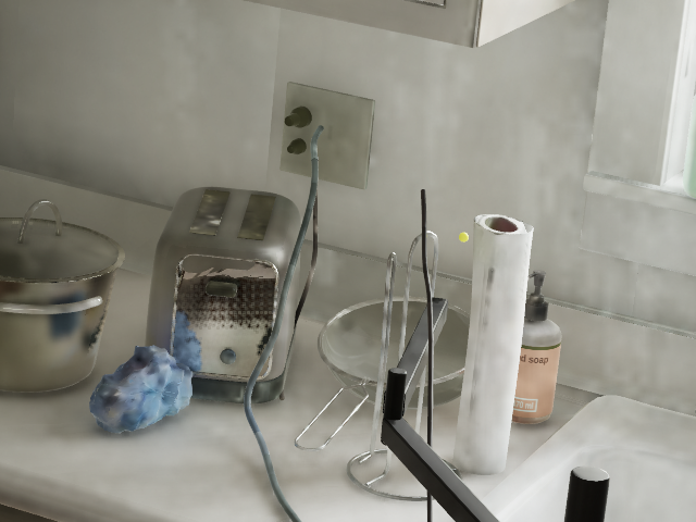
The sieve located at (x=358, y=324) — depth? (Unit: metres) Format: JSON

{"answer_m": 2.88}

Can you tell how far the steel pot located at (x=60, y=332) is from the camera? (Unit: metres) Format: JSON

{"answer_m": 2.69}

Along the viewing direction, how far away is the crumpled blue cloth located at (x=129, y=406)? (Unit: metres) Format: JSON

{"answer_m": 2.62}

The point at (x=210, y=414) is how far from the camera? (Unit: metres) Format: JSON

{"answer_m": 2.71}

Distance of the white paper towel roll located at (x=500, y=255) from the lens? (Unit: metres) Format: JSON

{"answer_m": 2.53}

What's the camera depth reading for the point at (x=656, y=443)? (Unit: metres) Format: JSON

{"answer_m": 2.73}

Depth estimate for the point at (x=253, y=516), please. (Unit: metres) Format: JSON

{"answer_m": 2.48}

